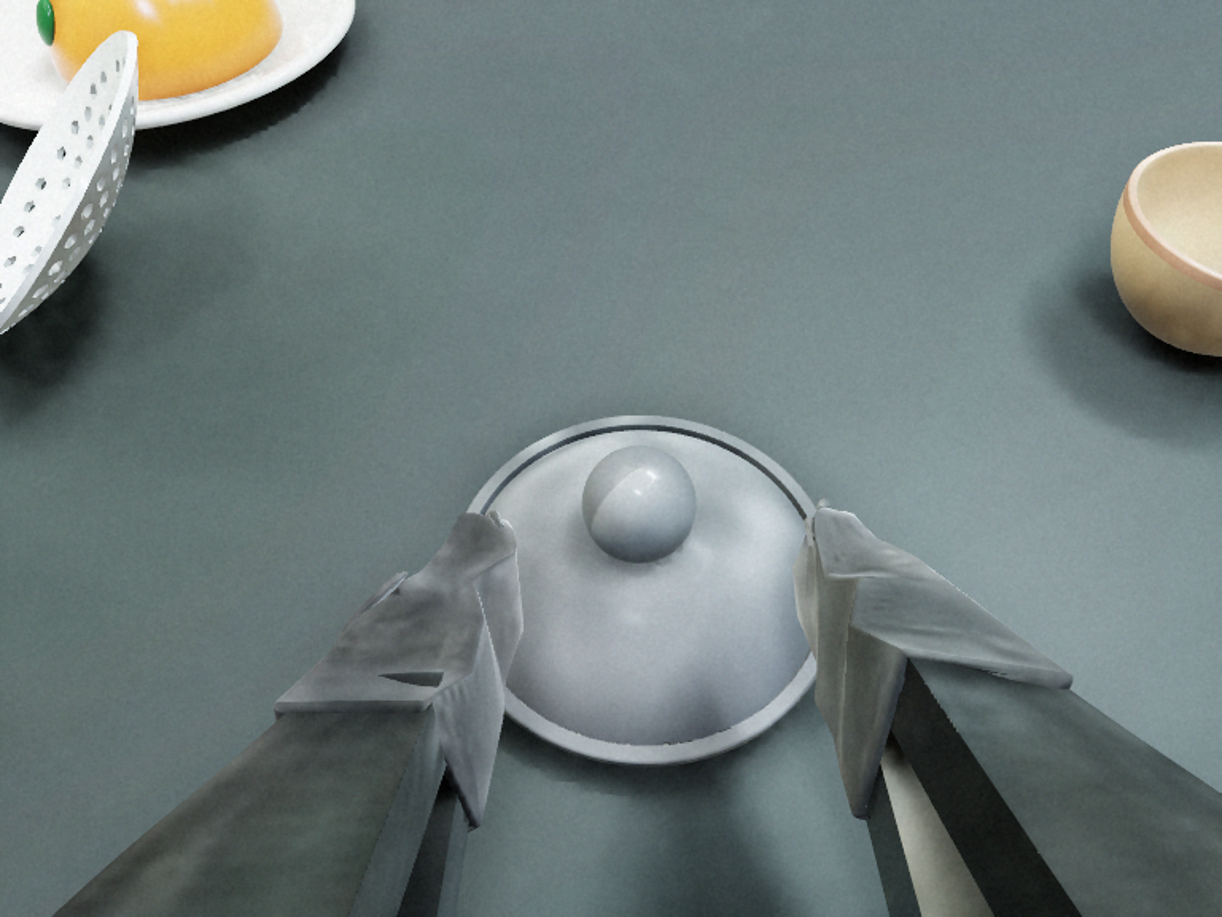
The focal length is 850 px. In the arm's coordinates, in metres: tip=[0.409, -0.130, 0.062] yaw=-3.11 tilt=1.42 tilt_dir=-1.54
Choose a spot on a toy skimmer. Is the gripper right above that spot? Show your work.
Toy skimmer: at (32, 271)
Going straight down, the gripper lands at: (654, 593)
Gap right in the picture ≈ -0.094 m
Gap up in the picture ≈ 0.049 m
Picture right, in the arm's axes = (cos(yaw), sin(yaw)) = (cos(-3.11), sin(-3.11)) = (-1.000, -0.032)
Picture up, in the arm's axes = (-sin(yaw), cos(yaw)) = (0.032, -1.000)
Move = gap right × picture right + gap up × picture up = -0.094 × (-1.000, -0.032) + 0.049 × (0.032, -1.000) = (0.096, -0.046) m
New position = tip + move = (0.409, -0.130) + (0.096, -0.046) = (0.505, -0.176) m
Distance to move = √(0.096² + (-0.046)²) = 0.106 m
Lined up (within 0.02 m)? 0.106 ≥ 0.02, so no
